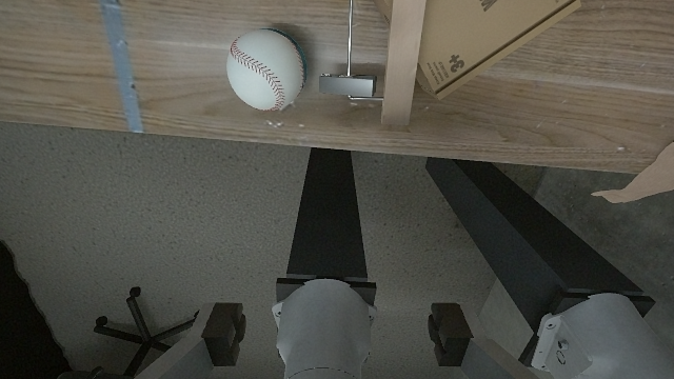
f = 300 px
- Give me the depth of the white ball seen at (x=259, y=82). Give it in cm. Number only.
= 25.9
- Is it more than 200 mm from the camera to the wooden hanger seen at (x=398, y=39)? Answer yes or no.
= Yes.
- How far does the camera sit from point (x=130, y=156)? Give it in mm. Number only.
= 1290
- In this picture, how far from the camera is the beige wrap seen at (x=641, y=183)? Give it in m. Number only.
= 0.422
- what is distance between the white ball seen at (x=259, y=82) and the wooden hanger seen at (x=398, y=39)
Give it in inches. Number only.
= 5.1
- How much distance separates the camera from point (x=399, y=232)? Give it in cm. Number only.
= 149.5
